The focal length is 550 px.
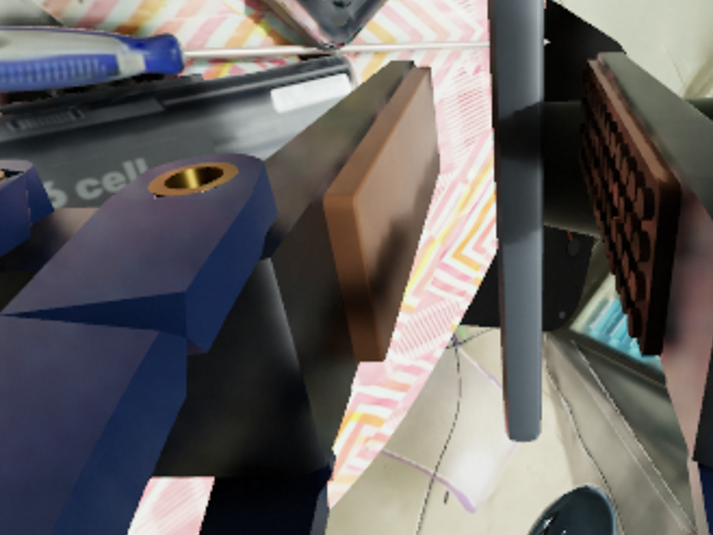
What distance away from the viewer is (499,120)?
0.280 feet

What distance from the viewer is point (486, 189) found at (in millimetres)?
368

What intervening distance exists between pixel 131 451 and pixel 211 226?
15mm

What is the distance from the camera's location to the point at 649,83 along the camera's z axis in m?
0.066

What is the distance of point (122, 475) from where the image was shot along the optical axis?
2.5 cm

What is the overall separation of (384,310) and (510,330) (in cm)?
5.7

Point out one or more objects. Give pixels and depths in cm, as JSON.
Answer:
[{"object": "blue handled screwdriver", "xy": [79, 63], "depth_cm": 24.9}]

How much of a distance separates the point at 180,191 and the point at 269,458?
0.080ft

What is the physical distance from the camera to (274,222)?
0.154ft

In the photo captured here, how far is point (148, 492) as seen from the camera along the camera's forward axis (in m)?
0.329

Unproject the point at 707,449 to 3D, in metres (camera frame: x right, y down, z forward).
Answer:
(0.030, 0.016, 0.042)

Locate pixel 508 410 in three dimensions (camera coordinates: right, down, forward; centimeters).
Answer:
(3.6, 3.2, 12.3)

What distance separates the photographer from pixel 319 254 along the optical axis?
2.02 inches

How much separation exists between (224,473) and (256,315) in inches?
0.73

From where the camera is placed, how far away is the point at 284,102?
0.928ft
